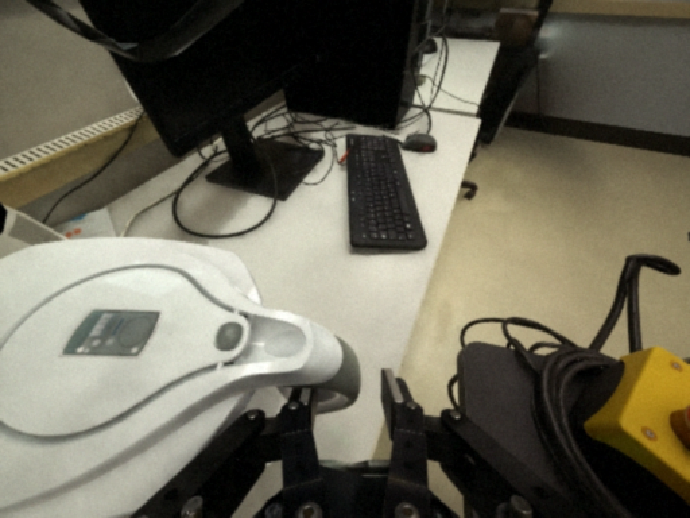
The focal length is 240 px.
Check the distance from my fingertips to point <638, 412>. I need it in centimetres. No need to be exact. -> Around 21 centimeters
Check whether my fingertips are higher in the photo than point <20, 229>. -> No
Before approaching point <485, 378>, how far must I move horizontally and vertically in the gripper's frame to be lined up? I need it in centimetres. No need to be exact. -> Right: 14 centimeters, then down: 4 centimeters
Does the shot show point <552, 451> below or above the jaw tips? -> Below
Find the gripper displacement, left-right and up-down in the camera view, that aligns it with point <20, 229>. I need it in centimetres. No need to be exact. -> Left: 36 centimeters, then up: 11 centimeters
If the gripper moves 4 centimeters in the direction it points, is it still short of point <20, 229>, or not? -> Yes
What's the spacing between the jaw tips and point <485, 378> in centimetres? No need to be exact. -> Around 17 centimeters
